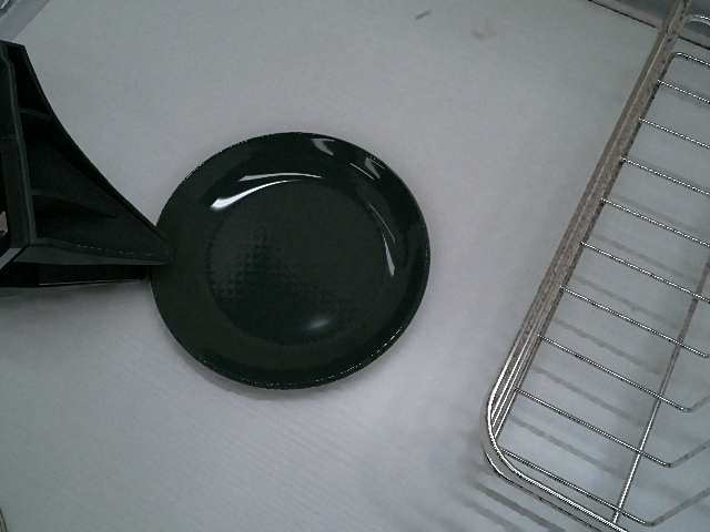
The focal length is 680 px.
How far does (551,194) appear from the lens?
1.333 feet

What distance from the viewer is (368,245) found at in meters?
0.389

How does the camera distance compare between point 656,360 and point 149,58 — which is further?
point 149,58

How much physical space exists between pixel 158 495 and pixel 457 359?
169mm

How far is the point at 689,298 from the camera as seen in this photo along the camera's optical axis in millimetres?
382

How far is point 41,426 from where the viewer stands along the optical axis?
13.82 inches

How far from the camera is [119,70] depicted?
437 millimetres

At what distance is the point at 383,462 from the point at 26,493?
179 millimetres

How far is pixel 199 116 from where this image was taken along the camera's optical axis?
0.424 metres

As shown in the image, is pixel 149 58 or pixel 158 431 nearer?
pixel 158 431

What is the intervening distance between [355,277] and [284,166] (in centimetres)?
8.2

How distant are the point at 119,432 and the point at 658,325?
0.296m

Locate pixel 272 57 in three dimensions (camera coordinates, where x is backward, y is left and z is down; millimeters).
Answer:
(-443, 54, -137)

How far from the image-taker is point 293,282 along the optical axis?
38.0 cm

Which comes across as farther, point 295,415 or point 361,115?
point 361,115

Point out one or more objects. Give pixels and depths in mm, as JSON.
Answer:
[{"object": "silver wire dish rack", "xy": [503, 468], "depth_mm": 239}, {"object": "black plate", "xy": [295, 217], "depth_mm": 395}]

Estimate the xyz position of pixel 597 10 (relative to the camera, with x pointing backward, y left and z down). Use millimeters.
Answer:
(-461, -165, -174)

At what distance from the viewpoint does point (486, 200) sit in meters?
0.404
